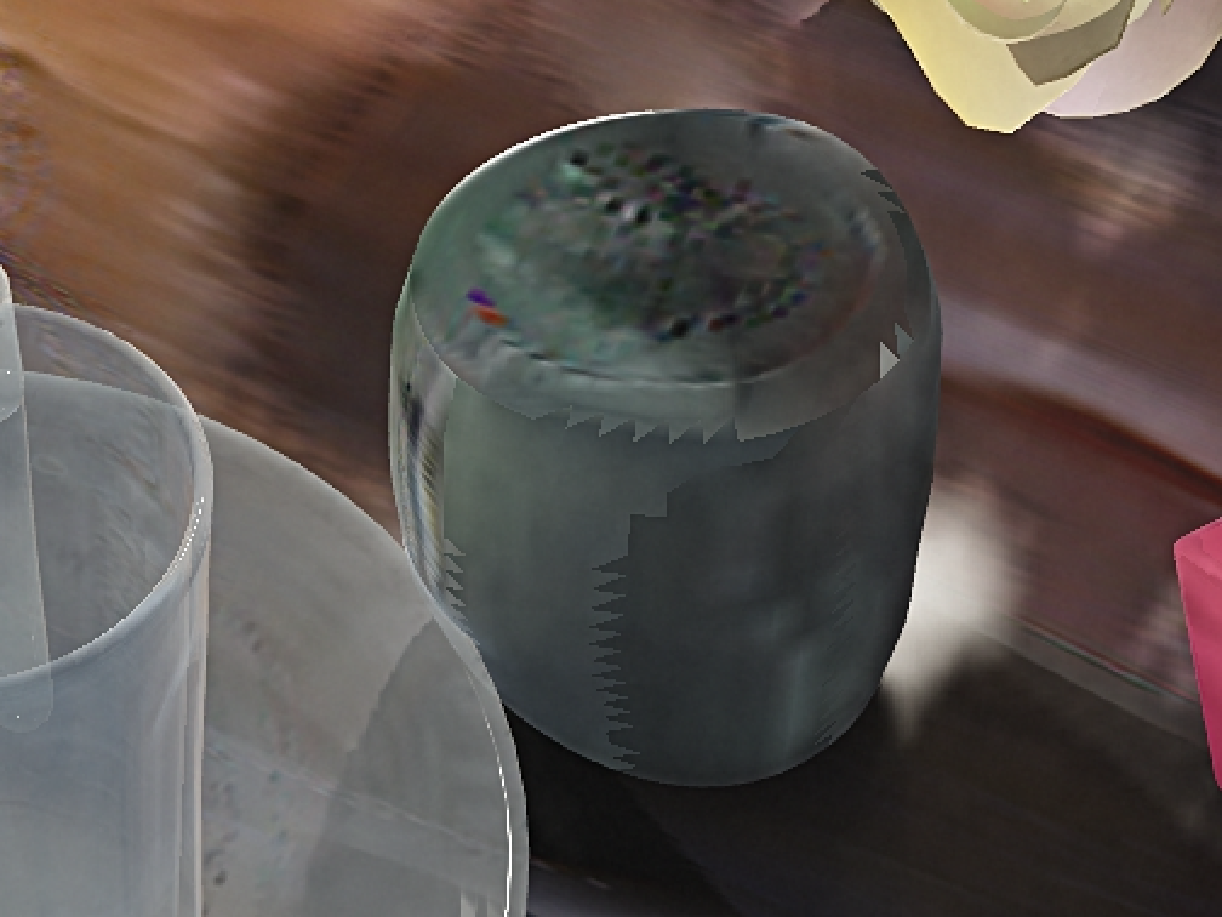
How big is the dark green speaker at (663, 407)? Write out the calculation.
True size ≈ 12.2 cm
Opposite edges: (649, 780), (676, 109)
Size in the image = √((676 - 649)² + (780 - 109)²) = 672 px
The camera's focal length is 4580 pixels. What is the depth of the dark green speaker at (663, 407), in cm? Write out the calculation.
Distance = focal length × true size / size in the image = 4580 × 12.2 / 672 = 83.1 cm
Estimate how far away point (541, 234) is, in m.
0.789
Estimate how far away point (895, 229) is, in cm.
79.4
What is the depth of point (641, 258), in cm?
78.6
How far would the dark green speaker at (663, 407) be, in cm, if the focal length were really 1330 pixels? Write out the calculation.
Distance = focal length × true size / size in the image = 1330 × 12.2 / 672 = 24.1 cm
